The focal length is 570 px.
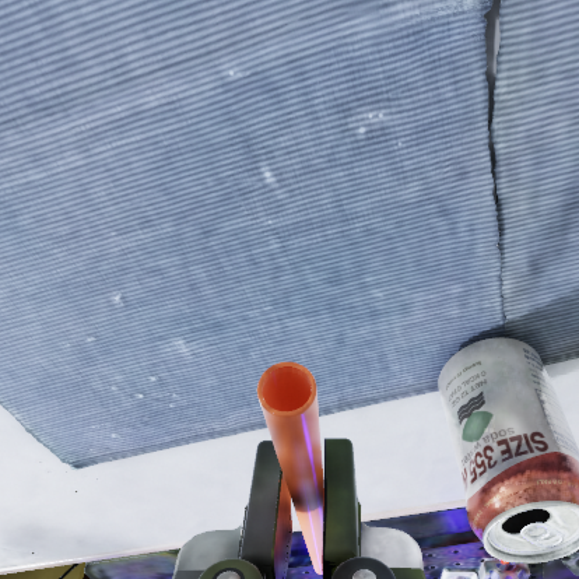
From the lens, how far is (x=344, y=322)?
339 mm

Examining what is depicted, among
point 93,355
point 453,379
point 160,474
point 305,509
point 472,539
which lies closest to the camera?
point 305,509

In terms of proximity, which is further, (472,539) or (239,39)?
(472,539)

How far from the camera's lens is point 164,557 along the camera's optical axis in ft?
1.781

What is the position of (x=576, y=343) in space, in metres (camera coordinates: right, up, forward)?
(0.180, -0.034, 0.342)

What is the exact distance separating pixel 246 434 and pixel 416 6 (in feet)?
0.921

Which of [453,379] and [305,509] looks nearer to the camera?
[305,509]

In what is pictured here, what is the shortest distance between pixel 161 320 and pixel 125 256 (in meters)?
0.045

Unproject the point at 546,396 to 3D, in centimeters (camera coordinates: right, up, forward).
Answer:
(14.2, -5.9, 29.9)

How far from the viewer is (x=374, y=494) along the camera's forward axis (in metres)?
0.441

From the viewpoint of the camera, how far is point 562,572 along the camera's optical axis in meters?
0.548

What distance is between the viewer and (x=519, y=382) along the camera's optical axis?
0.301 m

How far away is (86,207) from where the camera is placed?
12.01 inches

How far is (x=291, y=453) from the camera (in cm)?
9.1

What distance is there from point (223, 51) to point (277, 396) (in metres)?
0.208

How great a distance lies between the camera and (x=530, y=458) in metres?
0.260

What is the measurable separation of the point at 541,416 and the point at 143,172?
236mm
